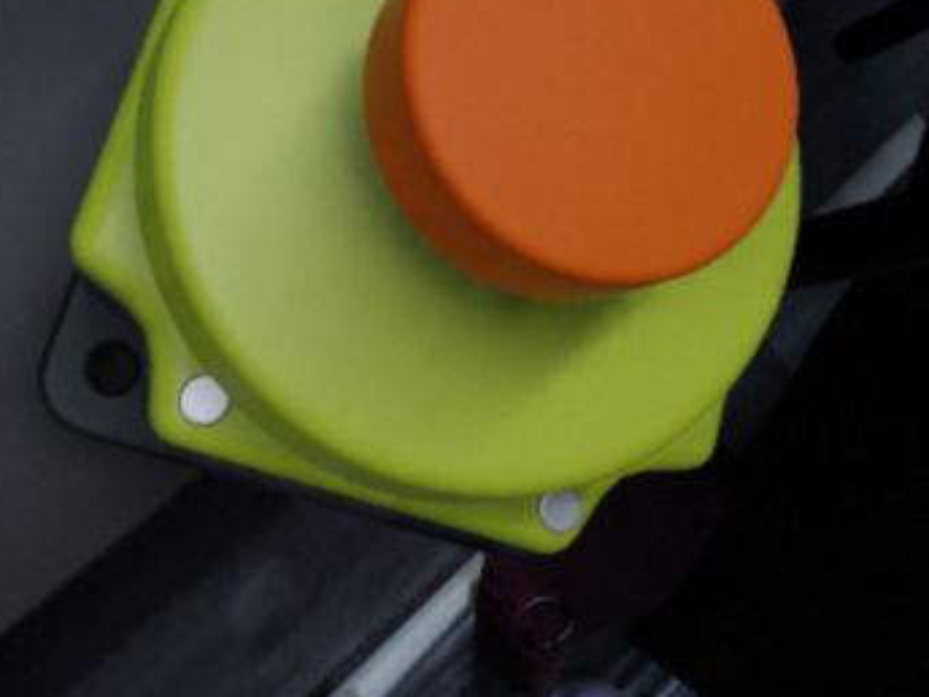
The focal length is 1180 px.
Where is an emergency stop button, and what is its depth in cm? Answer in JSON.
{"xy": [495, 276], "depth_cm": 10.9}
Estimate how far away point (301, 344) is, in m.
0.12
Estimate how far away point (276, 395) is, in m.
0.12
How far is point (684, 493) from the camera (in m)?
1.01
